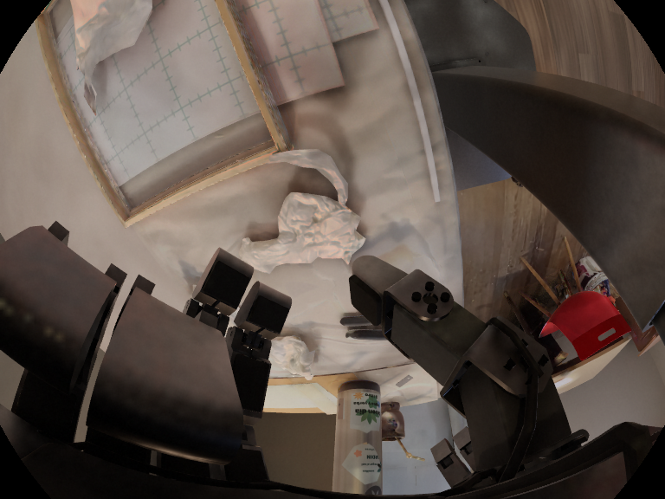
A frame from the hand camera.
Question: Going by depth from the camera, is the crumpled tissue at (x=300, y=234) the nearer one relative to pixel (x=369, y=22)? Write 1 for yes and 0 for no.
Answer: 0

Question: Going by depth from the camera, is the grid paper sheets at (x=313, y=59) the nearer one relative to the tall cylindrical container at (x=351, y=451)? Write 1 for yes and 0 for no.
Answer: 1

Question: Going by depth from the camera, is the crumpled white sheet at (x=89, y=92) the nearer one relative to the red chair at (x=584, y=311)? Write 1 for yes and 0 for no.
Answer: 1

Question: Going by depth from the camera, is pixel (x=476, y=222) the nearer one relative to pixel (x=520, y=119)? Write 1 for yes and 0 for no.
Answer: 0

Question: Going by depth from the camera, is pixel (x=495, y=145) the nearer one relative to pixel (x=448, y=108)? Write 1 for yes and 0 for no.
Answer: 1

Question: Going by depth from the camera, is pixel (x=497, y=334) the nearer one relative to pixel (x=469, y=53)? Write 1 for yes and 0 for no.
Answer: 1

